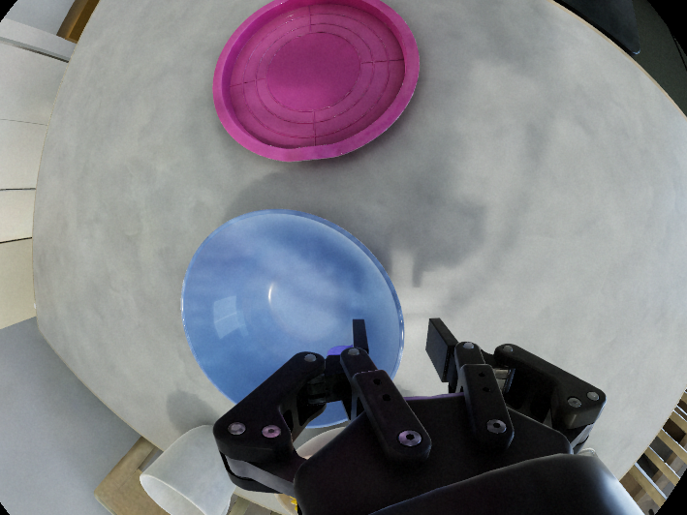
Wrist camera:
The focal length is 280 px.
Checking: how far is the pink plate at (326, 72) from my camera right now?
20.2 centimetres

Determine whether the spot at pixel (434, 320) or the spot at pixel (518, 146) is closer to the camera.
the spot at pixel (434, 320)

How far back from the lens is the spot at pixel (528, 396)?
9.1 centimetres

Is it the white mug at (202, 490) or the spot at pixel (136, 368) that's closer to the camera?
the white mug at (202, 490)

Give me the range from the camera to the spot at pixel (257, 71).
20.8 centimetres

Work out how far the spot at pixel (254, 338) is from the camera's viewpoint.
22.6 centimetres

